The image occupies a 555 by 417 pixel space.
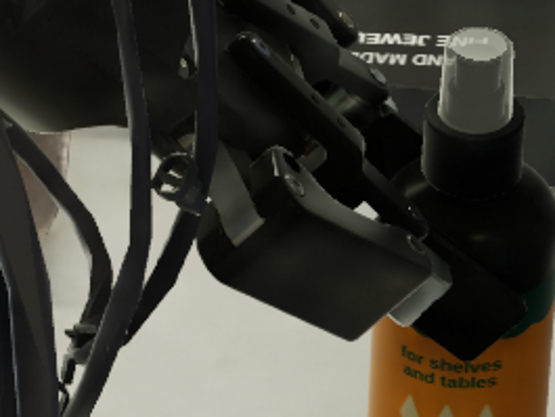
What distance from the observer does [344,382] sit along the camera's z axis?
1514 mm

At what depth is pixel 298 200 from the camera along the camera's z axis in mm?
1191

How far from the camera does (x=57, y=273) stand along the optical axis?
5.093 ft

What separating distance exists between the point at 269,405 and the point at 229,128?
0.308 meters

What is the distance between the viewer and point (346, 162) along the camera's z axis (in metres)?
1.237

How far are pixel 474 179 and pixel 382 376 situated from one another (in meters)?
0.066

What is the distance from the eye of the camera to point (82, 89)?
1.199m

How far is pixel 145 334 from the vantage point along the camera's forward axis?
5.021 ft

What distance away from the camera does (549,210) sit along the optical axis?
50.43 inches

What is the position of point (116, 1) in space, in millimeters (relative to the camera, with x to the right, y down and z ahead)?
(-31, -40, 1006)

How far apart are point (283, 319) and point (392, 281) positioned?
1.029 feet

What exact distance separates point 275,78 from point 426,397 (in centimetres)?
11.0

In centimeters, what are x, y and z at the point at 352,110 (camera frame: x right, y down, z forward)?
(1.8, -2.4, 129.0)

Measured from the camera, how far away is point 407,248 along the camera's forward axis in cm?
122.6

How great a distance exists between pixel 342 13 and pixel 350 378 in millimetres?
234

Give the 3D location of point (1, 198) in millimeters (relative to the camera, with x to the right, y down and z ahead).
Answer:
(-32, -1, 615)

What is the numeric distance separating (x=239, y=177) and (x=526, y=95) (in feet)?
1.233

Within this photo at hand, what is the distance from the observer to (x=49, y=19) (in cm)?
118.4
